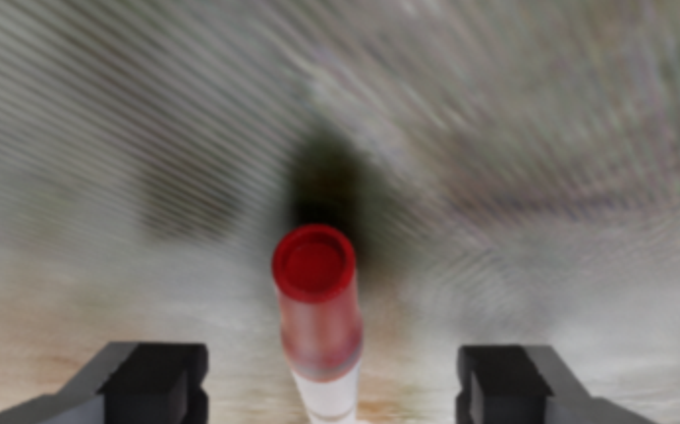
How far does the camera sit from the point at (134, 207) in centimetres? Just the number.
6.7
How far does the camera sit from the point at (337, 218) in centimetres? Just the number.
7.0
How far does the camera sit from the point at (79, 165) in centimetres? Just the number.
5.9
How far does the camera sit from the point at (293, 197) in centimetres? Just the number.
6.5
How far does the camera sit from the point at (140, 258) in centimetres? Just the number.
8.2
